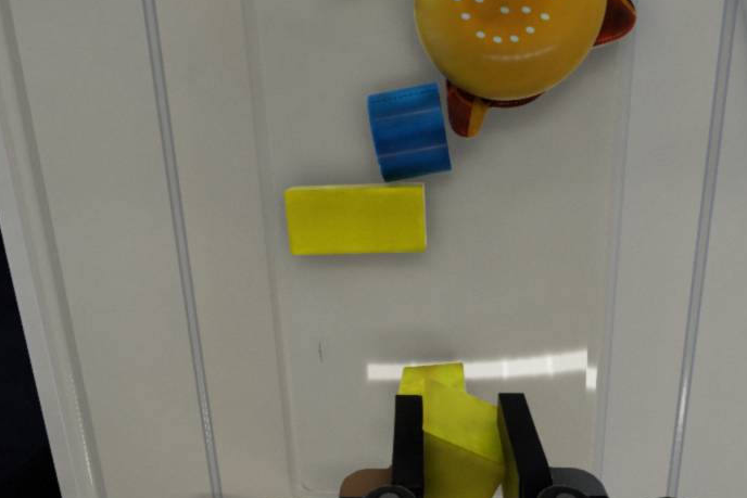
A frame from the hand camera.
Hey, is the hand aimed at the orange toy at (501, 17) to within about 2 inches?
No.
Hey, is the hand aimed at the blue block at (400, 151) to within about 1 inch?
No.
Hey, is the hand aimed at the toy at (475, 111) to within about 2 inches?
No.
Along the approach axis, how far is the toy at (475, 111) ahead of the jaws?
3.5 inches.
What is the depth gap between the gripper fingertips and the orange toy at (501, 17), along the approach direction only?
2.8 inches.
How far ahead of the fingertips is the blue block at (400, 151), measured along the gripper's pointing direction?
3.5 inches.
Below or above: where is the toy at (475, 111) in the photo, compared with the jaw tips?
Above.
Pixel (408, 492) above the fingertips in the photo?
No.
